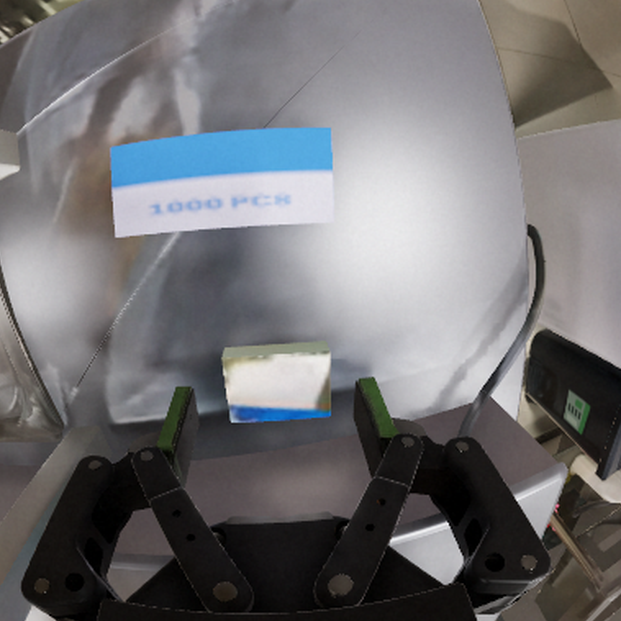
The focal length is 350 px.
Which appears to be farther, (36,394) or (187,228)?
(36,394)

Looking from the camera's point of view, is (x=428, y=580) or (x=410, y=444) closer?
(x=428, y=580)

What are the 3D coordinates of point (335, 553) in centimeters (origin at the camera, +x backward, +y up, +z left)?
(-7.1, -5.9, -0.7)

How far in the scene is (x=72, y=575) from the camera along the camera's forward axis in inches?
2.27

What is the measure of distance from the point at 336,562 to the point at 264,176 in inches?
4.91

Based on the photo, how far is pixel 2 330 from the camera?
0.463 feet

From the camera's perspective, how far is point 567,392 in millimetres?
1022

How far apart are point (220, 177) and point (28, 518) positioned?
0.164 metres

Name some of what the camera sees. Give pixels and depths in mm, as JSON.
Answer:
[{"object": "small white block", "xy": [262, 377], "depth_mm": 155}]

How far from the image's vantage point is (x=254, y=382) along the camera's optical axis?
0.156 meters

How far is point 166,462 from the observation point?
100mm

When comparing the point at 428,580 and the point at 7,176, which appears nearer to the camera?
the point at 428,580

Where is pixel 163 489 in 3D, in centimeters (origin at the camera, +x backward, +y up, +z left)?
(-9.0, -5.4, 4.3)

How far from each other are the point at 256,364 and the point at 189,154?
0.092 meters

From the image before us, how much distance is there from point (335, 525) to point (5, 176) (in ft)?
0.694

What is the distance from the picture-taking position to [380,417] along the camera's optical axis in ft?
0.415

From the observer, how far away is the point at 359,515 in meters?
0.081

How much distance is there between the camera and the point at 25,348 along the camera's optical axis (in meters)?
0.149
